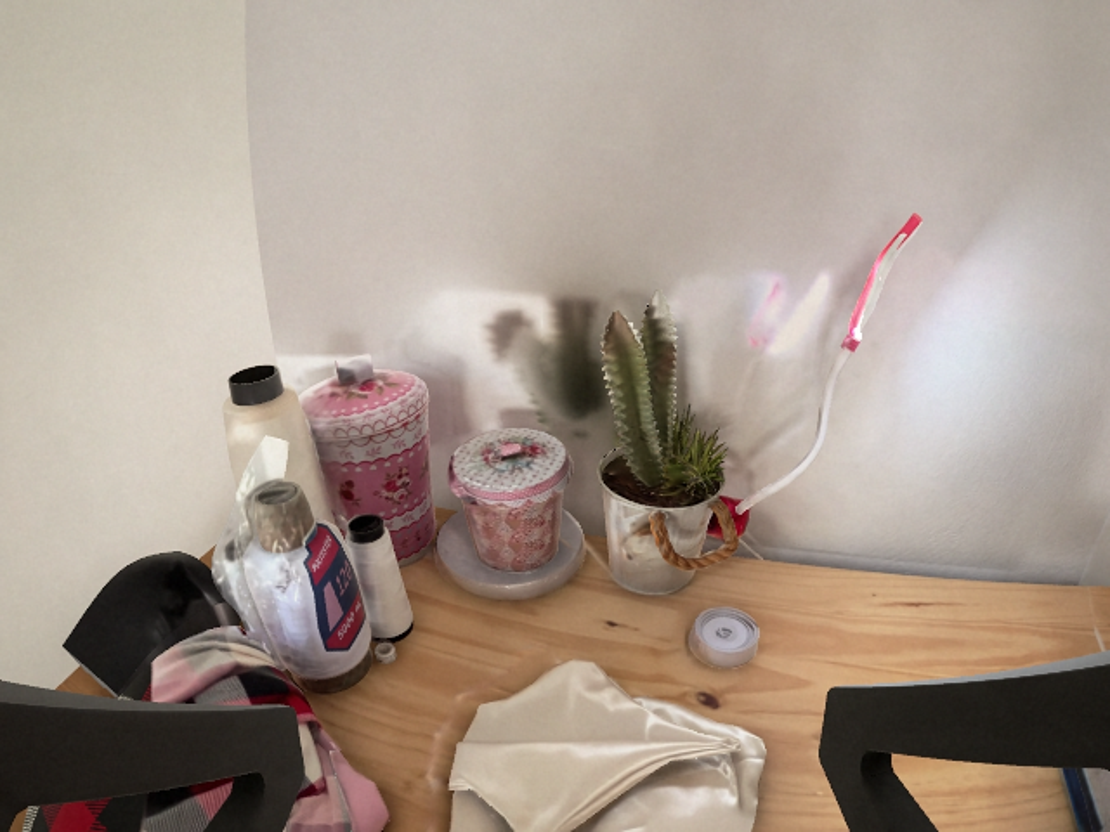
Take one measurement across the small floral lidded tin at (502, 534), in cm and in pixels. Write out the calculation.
Actual span: about 8.4 cm
Endpoints: (471, 538), (559, 529)
Span in the image = sqrt((559 - 471)^2 + (538 - 529)^2) = 88 px
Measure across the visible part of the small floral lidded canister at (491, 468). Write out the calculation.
Actual span: about 11.6 cm
Endpoints: (447, 468), (574, 468)
Span in the image = 574 - 447 = 127 px
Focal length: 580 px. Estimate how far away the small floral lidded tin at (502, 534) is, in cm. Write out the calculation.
Distance = focal length * actual span / span in the image = 580 * 8.4 / 88 = 55.4 cm
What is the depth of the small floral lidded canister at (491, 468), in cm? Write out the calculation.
Distance = focal length * actual span / span in the image = 580 * 11.6 / 127 = 53.0 cm
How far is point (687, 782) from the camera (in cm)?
32.0
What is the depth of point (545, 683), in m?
0.410
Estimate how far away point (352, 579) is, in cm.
41.4
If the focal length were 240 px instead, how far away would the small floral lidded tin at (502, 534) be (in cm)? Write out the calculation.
Distance = focal length * actual span / span in the image = 240 * 8.4 / 88 = 22.9 cm
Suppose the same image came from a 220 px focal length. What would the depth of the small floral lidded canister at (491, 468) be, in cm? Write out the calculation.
Distance = focal length * actual span / span in the image = 220 * 11.6 / 127 = 20.1 cm
